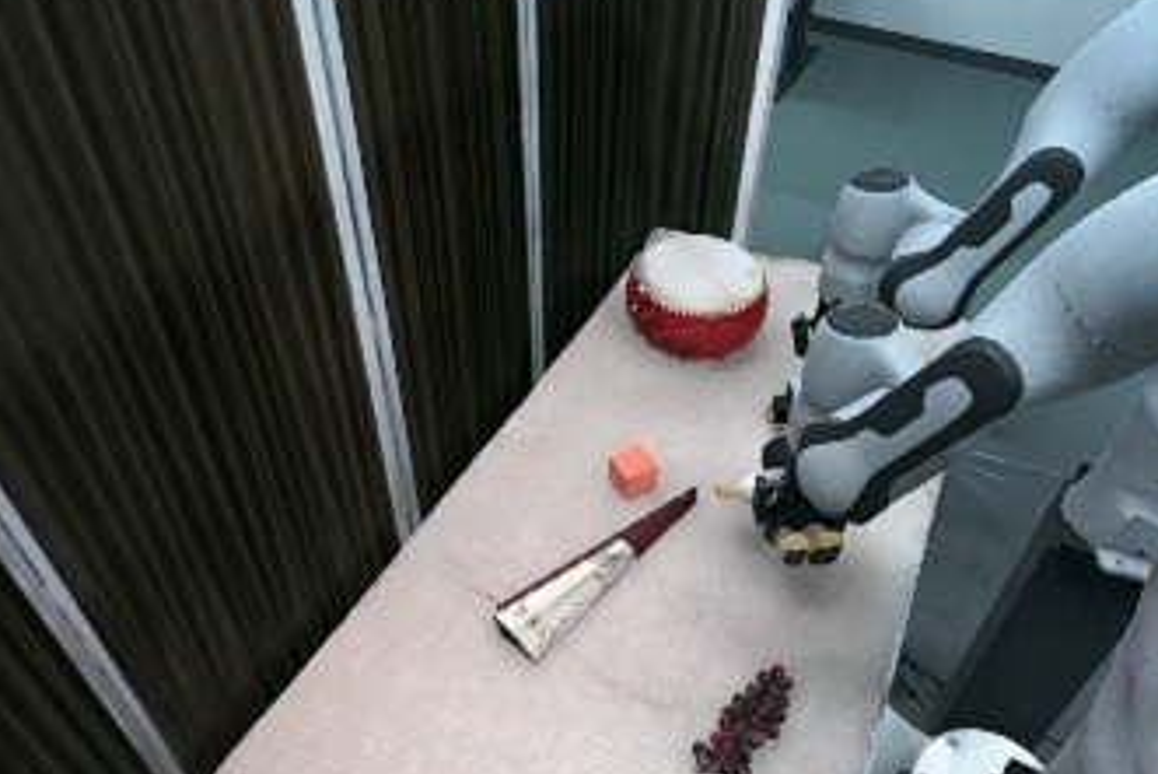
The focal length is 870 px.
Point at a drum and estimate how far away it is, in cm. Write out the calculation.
Location: (666, 302)
Endpoints: (626, 299), (769, 299)
Size in the image = 769 - 626 = 143 px
Physical size ≈ 22.9 cm
Depth = focal length * physical size / size in the image = 870 * 22.9 / 143 = 139.3 cm
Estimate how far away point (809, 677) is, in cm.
101.5
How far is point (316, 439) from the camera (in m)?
1.31
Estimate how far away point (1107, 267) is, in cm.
55.7
